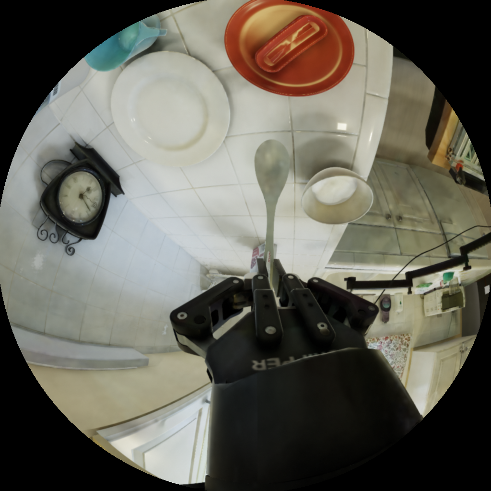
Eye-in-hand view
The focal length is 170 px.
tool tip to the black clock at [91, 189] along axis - 153mm
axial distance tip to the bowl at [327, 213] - 149mm
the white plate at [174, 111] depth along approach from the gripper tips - 93mm
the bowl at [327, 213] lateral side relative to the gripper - Right
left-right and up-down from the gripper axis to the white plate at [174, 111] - Left 128mm, then up 208mm
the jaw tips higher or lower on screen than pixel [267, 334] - Higher
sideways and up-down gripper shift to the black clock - Left 378mm, then up 114mm
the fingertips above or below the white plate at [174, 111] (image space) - Below
